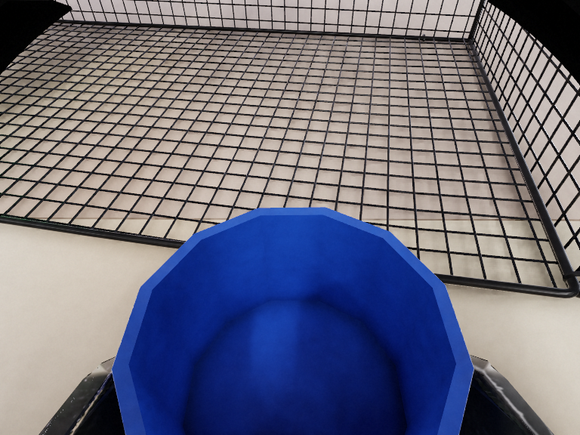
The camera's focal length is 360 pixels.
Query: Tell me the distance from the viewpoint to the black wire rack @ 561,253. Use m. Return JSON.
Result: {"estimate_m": 0.146}
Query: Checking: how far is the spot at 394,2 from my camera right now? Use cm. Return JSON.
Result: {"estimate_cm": 41.0}
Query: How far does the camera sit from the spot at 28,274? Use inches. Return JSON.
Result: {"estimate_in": 6.2}
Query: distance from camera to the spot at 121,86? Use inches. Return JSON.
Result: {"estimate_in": 10.9}
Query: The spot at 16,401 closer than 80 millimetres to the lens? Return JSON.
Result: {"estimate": false}
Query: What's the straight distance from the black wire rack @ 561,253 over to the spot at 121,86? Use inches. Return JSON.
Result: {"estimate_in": 11.7}
